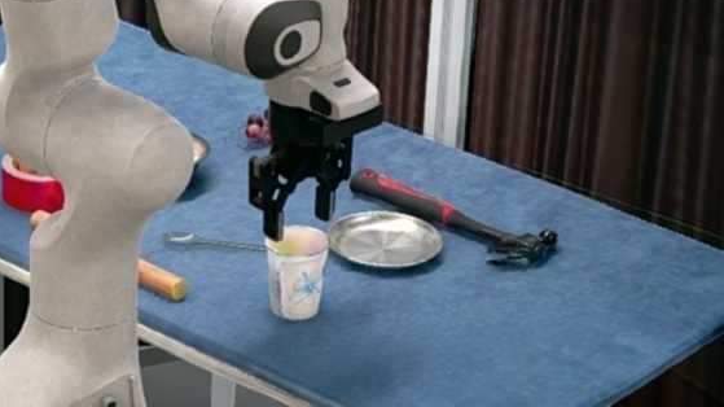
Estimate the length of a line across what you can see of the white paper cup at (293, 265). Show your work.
Real span ≈ 10.5 cm
Edge pixels: (283, 317), (301, 225)
Apparent span = √((301 - 283)² + (317 - 225)²) = 94 px
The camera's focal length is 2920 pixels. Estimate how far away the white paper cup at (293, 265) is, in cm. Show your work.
Depth = focal length · real span / apparent span = 2920 · 10.5 / 94 = 326.2 cm
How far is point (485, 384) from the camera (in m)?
3.152
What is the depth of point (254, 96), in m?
3.818
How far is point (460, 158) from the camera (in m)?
3.665
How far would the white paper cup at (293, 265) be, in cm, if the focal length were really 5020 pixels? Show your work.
Depth = focal length · real span / apparent span = 5020 · 10.5 / 94 = 560.7 cm
